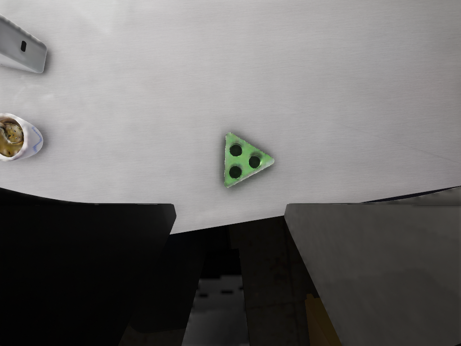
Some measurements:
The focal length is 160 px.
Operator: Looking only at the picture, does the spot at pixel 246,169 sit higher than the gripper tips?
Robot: yes
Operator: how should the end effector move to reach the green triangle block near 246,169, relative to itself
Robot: 16 millimetres to the right, 1 millimetre up, 54 millimetres forward
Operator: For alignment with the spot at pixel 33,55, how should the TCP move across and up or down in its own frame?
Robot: 180 millimetres to the left, then 94 millimetres up
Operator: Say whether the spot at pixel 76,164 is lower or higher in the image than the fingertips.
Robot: higher
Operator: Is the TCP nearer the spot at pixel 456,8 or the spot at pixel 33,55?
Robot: the spot at pixel 33,55
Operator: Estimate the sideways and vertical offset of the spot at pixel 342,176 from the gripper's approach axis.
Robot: 116 millimetres to the right, then 11 millimetres down
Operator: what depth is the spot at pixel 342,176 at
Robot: 161 millimetres
